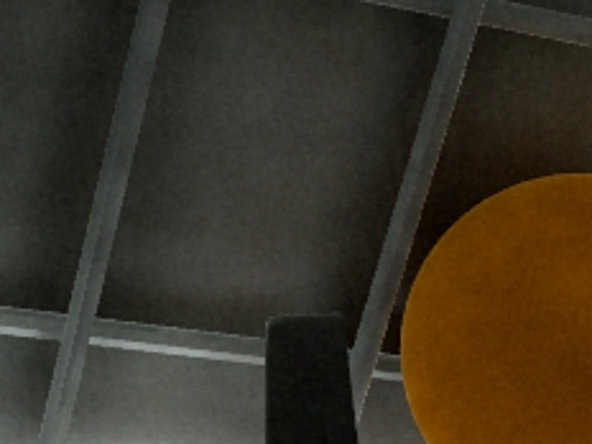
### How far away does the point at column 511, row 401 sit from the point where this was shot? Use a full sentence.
Measured from the camera, the point at column 511, row 401 is 0.176 m away.

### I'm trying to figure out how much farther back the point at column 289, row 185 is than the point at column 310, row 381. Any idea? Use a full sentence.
The additional distance from the camera to the point at column 289, row 185, beyond the point at column 310, row 381, is 0.046 m.

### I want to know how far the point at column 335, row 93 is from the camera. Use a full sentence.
The camera is separated from the point at column 335, row 93 by 0.194 m.

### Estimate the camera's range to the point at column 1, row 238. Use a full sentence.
The depth of the point at column 1, row 238 is 0.187 m.

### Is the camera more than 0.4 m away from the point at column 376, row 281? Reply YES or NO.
NO.

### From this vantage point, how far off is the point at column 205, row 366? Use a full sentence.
The distance from the camera to the point at column 205, row 366 comes out to 0.202 m.

